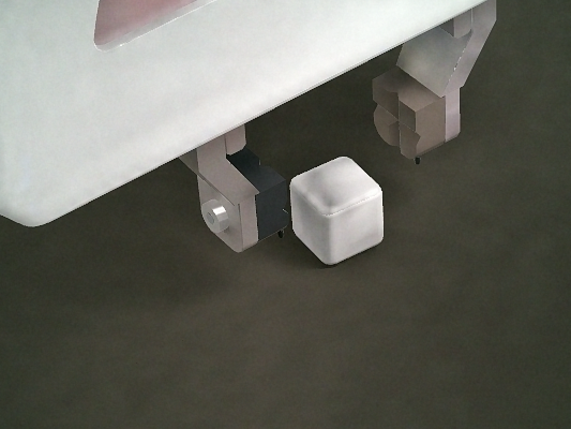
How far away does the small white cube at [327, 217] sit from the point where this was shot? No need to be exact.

58 centimetres

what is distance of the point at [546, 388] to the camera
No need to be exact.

55 centimetres

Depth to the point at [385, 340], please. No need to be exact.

57 centimetres

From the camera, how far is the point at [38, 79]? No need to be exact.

48 centimetres

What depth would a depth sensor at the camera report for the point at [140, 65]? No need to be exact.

50 centimetres

